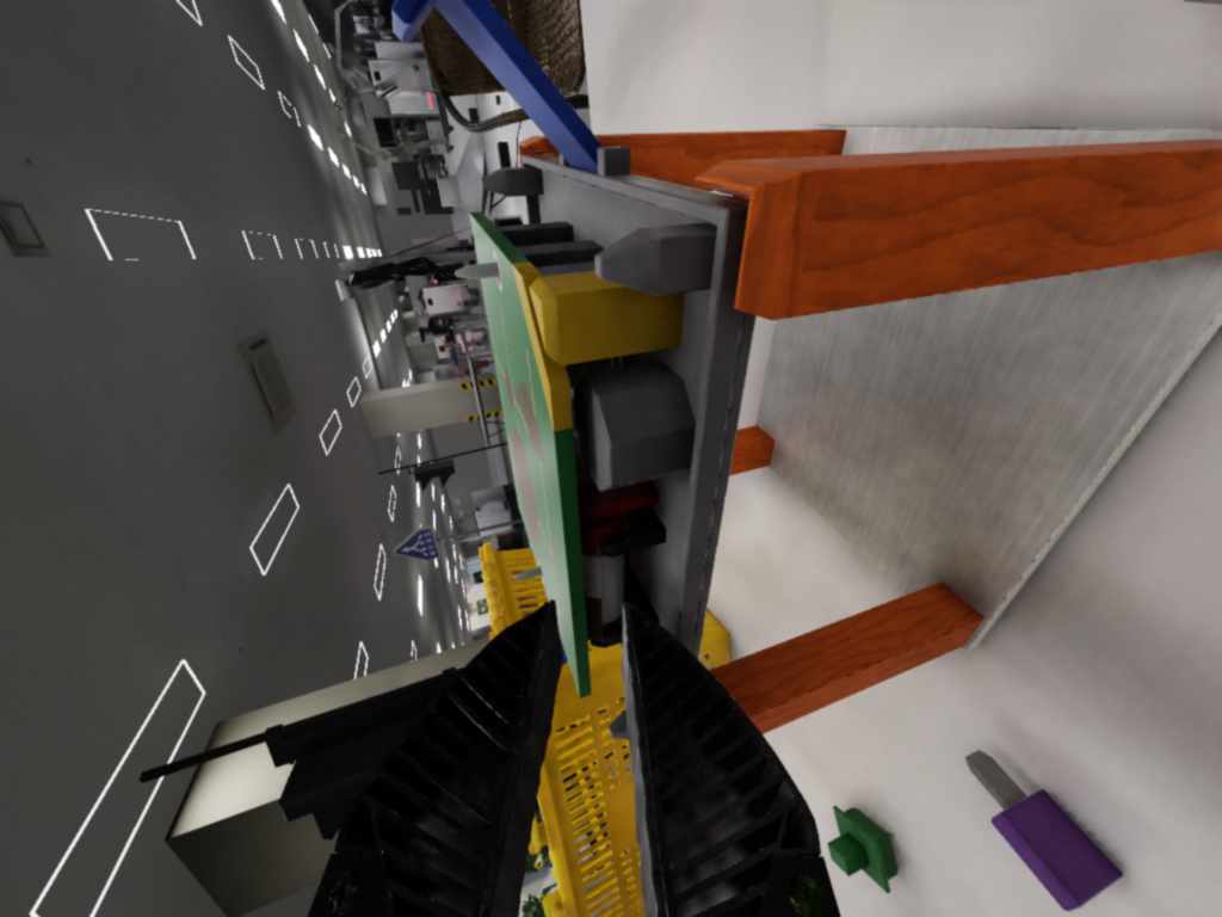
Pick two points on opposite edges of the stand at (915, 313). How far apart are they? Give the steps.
Actual size ~ 19.0 cm
Opposite edges: (907, 125), (932, 659)
Size in pixels = sqrt((932 - 907)**2 + (659 - 125)**2) = 535 px
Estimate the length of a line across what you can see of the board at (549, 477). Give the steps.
Actual size ~ 13.1 cm
Opposite edges: (510, 241), (586, 696)
Size in pixels = sqrt((586 - 510)**2 + (696 - 241)**2) = 461 px
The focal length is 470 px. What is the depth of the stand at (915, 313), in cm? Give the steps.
Depth = focal length * actual size / size in pixels = 470 * 19.0 / 535 = 16.7 cm
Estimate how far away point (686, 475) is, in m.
0.104
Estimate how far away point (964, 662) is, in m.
0.198
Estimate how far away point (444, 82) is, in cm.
144.1
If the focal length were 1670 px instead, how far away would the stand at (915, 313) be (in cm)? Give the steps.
Depth = focal length * actual size / size in pixels = 1670 * 19.0 / 535 = 59.3 cm
